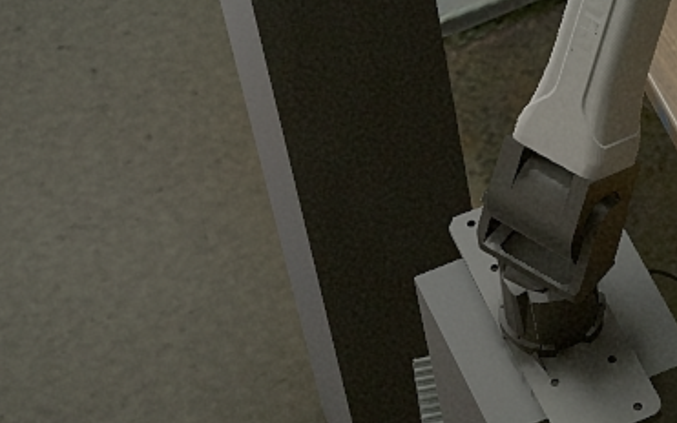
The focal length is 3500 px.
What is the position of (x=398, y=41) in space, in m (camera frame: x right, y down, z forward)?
(0.046, -0.131, 2.699)

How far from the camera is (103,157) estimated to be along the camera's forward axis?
3.514m

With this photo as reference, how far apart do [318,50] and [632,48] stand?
23.05 inches

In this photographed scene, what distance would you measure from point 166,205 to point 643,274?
1.242 m

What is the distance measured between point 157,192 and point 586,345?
4.196 feet

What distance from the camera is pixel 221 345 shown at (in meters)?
3.359

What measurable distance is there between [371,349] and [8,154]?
0.673 m

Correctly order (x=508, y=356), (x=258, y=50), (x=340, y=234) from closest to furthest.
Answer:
1. (x=508, y=356)
2. (x=258, y=50)
3. (x=340, y=234)

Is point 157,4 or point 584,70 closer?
point 584,70

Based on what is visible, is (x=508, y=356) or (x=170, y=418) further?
(x=170, y=418)

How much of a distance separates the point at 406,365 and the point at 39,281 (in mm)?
539

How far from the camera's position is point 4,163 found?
352.7cm

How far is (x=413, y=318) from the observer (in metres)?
2.981

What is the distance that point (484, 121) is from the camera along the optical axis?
3.477m

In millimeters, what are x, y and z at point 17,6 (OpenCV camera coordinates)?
(-334, -213, 3648)

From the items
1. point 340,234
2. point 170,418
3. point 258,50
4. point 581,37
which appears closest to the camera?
point 581,37

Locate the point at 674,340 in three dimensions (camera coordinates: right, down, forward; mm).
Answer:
(216, 83, 2249)

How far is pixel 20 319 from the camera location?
3409 mm

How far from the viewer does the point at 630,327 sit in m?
2.260

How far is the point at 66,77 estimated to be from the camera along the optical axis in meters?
3.582

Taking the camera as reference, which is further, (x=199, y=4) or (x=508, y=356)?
(x=199, y=4)

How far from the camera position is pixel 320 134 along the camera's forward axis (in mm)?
2748

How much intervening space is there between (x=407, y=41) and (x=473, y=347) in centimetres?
48.9
